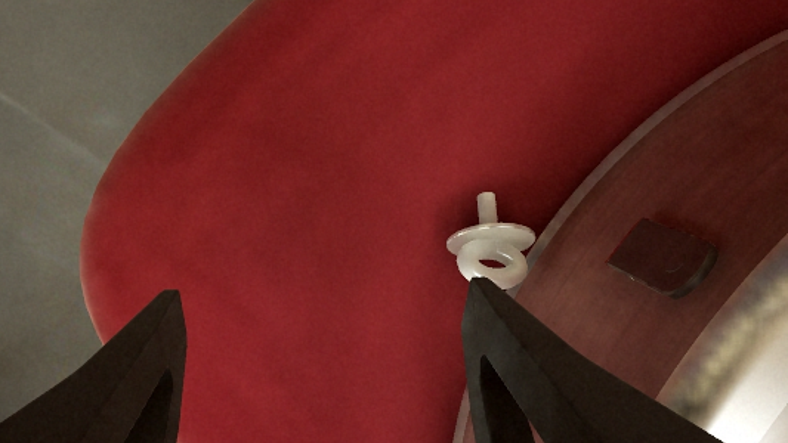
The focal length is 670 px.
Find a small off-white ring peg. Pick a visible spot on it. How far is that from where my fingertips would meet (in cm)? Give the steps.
Where the fingertips would meet: at (323, 307), depth: about 12.8 cm
Small off-white ring peg: at (510, 235), depth: about 20.3 cm
Forward = object depth - fingertip depth = 20.3 - 12.8 = 7.5 cm
Right of the fingertips: about 5.8 cm
Down from the fingertips: about -1.7 cm
Total distance = sqrt(forward^2 + right^2 + down^2) = sqrt(7.5^2 + 5.8^2 + (-1.7)^2) = 9.6 cm
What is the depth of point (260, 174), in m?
0.210
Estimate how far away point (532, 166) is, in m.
0.218
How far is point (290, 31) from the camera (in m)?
0.204
